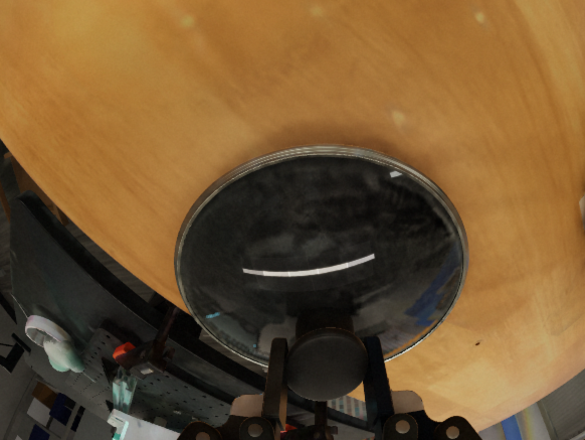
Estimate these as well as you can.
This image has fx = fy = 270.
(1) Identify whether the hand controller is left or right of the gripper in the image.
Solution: Looks like left.
